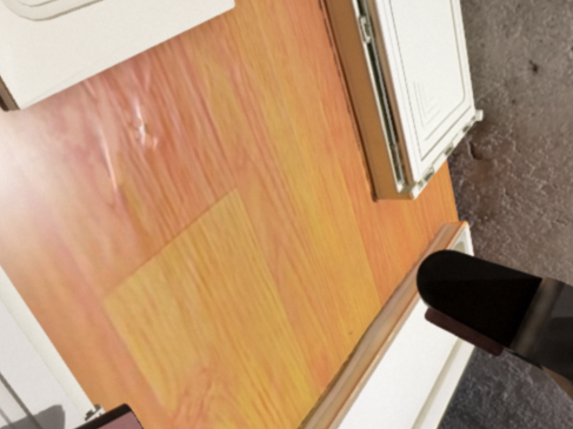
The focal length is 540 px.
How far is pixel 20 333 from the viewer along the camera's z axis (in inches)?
10.06

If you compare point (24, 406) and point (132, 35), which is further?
point (132, 35)

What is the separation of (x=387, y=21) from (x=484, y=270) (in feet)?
1.32

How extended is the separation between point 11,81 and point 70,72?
0.03 m

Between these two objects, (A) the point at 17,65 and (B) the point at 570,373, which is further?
(A) the point at 17,65

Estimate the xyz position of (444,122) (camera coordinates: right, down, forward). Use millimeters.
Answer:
(175, -102, 591)

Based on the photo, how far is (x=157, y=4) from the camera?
1.110ft

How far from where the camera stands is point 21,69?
0.28 metres

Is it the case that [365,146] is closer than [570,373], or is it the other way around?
[570,373]

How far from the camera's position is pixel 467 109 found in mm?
646

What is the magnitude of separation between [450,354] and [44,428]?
60.3 cm

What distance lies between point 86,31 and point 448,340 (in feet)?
2.04

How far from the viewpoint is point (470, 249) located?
724 millimetres

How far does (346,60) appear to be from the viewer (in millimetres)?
507

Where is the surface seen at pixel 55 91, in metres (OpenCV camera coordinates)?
(-0.120, -0.065, 0.293)

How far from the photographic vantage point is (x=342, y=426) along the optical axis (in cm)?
53.5

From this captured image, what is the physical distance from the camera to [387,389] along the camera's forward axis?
0.61 m
